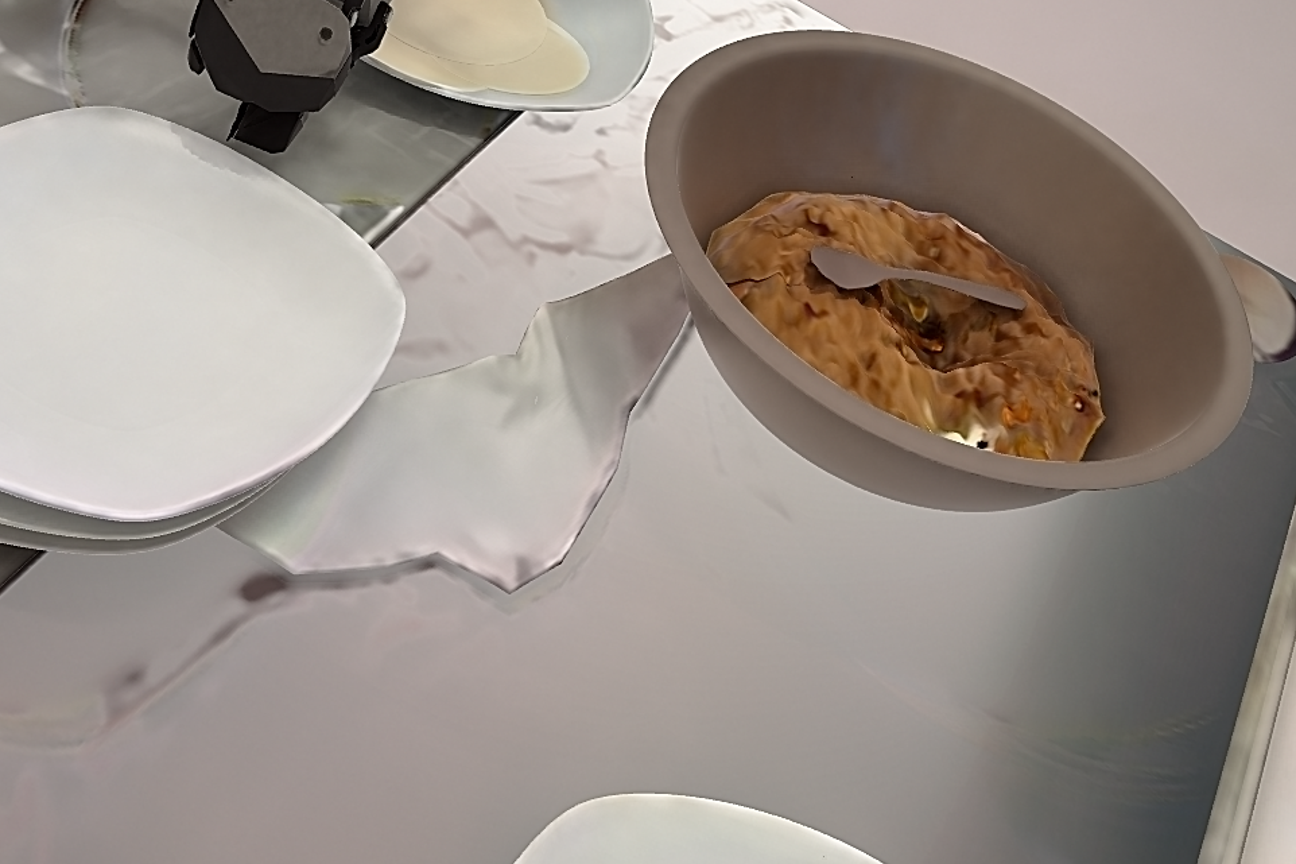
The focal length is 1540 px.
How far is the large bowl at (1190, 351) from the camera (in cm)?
65.2
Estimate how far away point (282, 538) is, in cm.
55.5
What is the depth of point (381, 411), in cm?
60.8
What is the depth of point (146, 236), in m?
0.602
